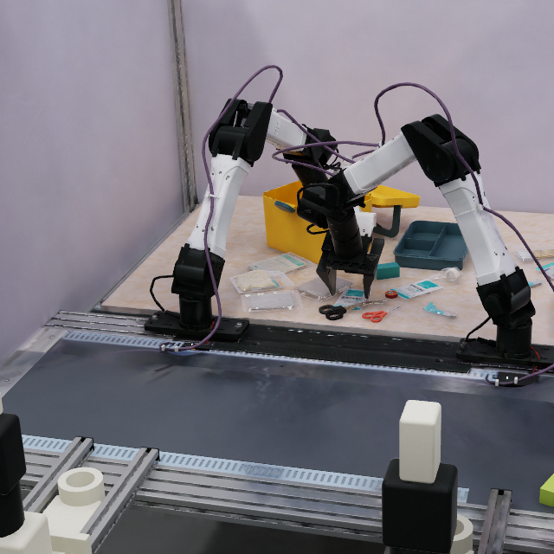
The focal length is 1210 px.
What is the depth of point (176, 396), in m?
2.14
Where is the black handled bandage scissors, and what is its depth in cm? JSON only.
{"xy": [336, 311], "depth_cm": 243.2}
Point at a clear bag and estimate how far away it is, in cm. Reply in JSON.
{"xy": [254, 280], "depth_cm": 257.1}
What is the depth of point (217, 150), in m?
2.37
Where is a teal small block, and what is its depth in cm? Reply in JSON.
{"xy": [383, 273], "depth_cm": 258.2}
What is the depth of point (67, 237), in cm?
252.5
